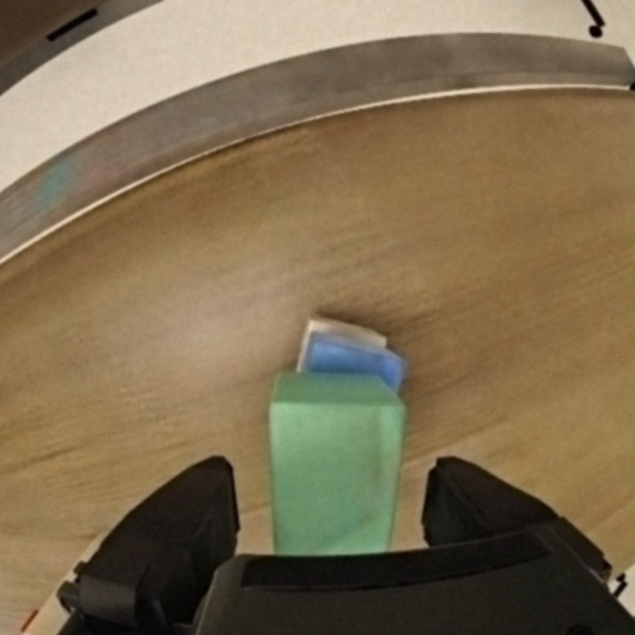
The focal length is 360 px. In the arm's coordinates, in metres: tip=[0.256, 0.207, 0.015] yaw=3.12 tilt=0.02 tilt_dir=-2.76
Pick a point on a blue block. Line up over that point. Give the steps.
Blue block: at (341, 352)
Spot straight below the gripper: (327, 468)
Offset right in the picture ≈ 0.004 m
Offset up in the picture ≈ 0.037 m
Picture right, in the arm's axes = (cos(yaw), sin(yaw)) = (cos(3.12), sin(3.12)) = (-1.000, 0.022)
Picture up, in the arm's axes = (-sin(yaw), cos(yaw)) = (-0.022, -1.000)
Move = offset right * picture right + offset up * picture up = 0.004 * (-1.000, 0.022) + 0.037 * (-0.022, -1.000) = (-0.005, -0.037) m
New position = tip + move = (0.256, 0.207) + (-0.005, -0.037) = (0.251, 0.170) m
Distance to move = sqrt((-0.005)^2 + (-0.037)^2) = 0.037 m
Lined up to begin with (within 0.02 m)? 0.037 >= 0.02, so no
